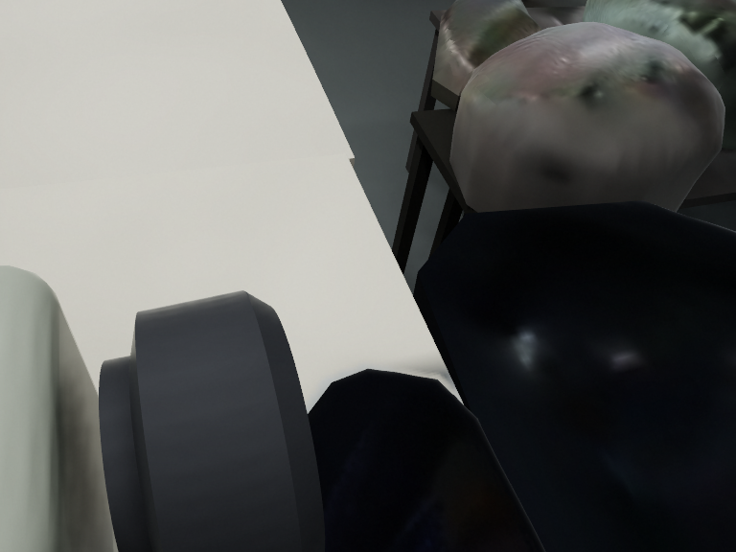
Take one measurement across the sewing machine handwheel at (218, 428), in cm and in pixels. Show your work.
Physical size ≈ 4.1 cm
Edges: (100, 443), (308, 417)
Size in the image = √((308 - 100)² + (443 - 417)²) = 210 px
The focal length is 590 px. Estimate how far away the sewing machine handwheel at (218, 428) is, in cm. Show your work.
Depth = focal length × physical size / size in the image = 590 × 4.1 / 210 = 11.5 cm
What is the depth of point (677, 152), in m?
0.85
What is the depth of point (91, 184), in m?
0.45
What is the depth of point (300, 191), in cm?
47.7
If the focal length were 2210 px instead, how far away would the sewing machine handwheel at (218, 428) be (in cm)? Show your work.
Depth = focal length × physical size / size in the image = 2210 × 4.1 / 210 = 43.1 cm
